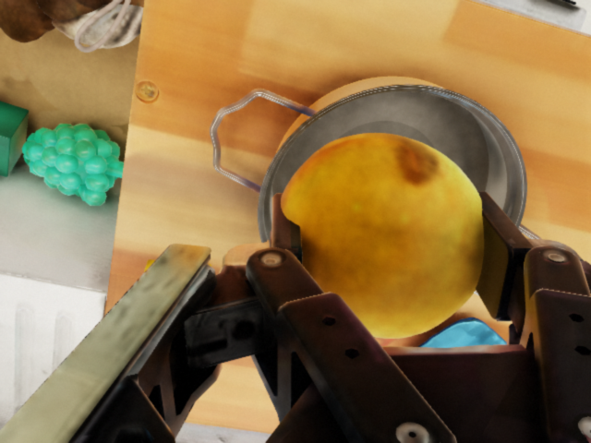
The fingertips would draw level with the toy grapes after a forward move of 128 mm.
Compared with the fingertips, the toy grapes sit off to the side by 155 mm to the left.
